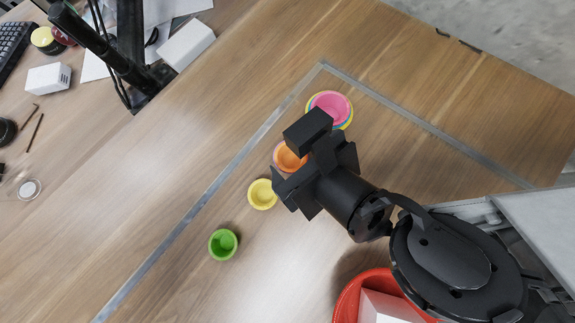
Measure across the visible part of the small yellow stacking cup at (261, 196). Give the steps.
Real size ≈ 5.5 cm
Edges: (256, 180), (266, 209)
Size in the image = √((266 - 256)² + (209 - 180)²) = 31 px
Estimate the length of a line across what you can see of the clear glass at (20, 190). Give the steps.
Real size ≈ 5.5 cm
Edges: (20, 177), (20, 200)
Size in the image = 200 - 177 = 23 px
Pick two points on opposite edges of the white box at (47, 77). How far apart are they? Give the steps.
Real size ≈ 7.5 cm
Edges: (44, 65), (51, 92)
Size in the image = √((51 - 44)² + (92 - 65)²) = 28 px
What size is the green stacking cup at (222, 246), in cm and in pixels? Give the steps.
Real size ≈ 5.2 cm
Edges: (222, 228), (222, 260)
Size in the image = 260 - 228 = 32 px
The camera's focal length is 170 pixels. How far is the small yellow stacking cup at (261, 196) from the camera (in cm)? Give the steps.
Distance = focal length × real size / size in the image = 170 × 5.5 / 31 = 30.2 cm
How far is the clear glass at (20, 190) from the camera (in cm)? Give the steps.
Distance = focal length × real size / size in the image = 170 × 5.5 / 23 = 40.7 cm
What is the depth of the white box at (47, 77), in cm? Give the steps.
Distance = focal length × real size / size in the image = 170 × 7.5 / 28 = 45.5 cm
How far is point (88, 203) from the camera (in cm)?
35.0
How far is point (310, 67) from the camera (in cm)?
39.0
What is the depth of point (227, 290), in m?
0.297
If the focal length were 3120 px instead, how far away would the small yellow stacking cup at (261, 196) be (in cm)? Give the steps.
Distance = focal length × real size / size in the image = 3120 × 5.5 / 31 = 553.5 cm
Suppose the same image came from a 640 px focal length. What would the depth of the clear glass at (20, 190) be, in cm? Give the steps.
Distance = focal length × real size / size in the image = 640 × 5.5 / 23 = 153.0 cm
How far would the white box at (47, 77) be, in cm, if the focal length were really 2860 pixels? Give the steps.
Distance = focal length × real size / size in the image = 2860 × 7.5 / 28 = 766.1 cm
